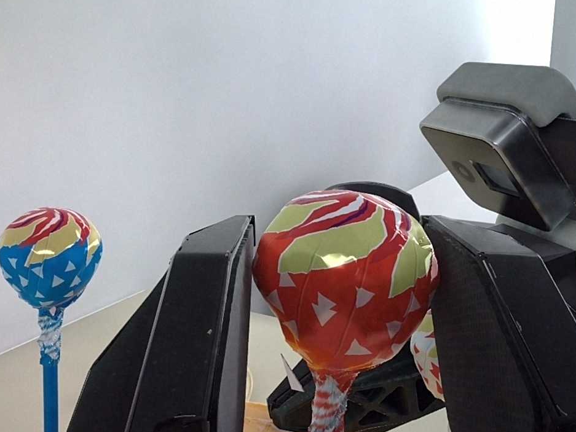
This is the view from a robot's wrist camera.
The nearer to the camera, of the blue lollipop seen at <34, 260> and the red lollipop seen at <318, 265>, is the red lollipop.
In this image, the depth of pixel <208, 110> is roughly 104 cm.
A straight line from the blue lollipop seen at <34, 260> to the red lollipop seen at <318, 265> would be 9 cm long.
